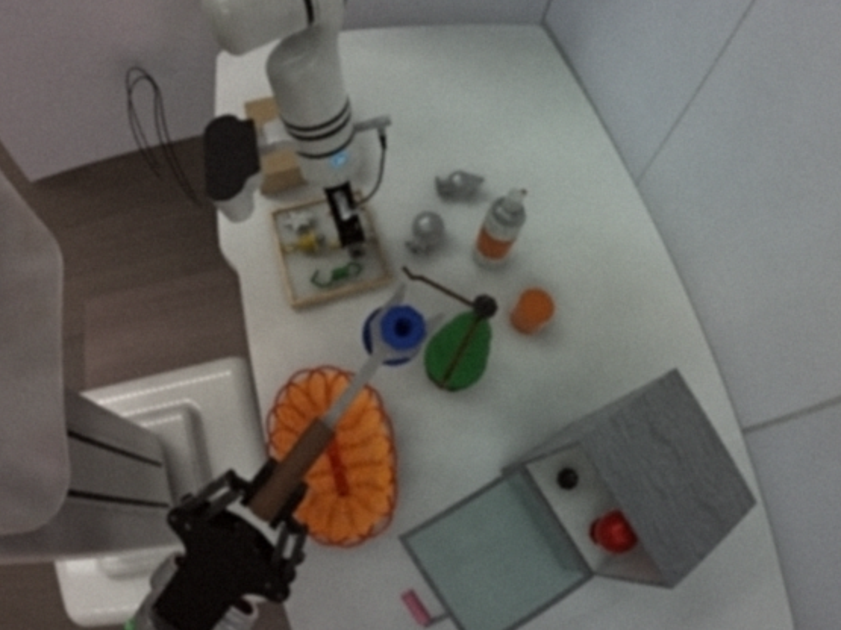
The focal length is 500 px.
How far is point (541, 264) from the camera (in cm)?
63.1
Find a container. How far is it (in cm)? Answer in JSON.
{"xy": [497, 249], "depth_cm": 56.4}
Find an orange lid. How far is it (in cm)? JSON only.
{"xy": [538, 305], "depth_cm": 56.1}
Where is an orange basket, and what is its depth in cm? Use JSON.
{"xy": [367, 500], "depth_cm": 47.8}
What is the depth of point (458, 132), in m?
0.69
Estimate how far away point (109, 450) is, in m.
0.58
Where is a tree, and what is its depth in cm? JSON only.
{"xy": [468, 349], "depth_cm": 43.6}
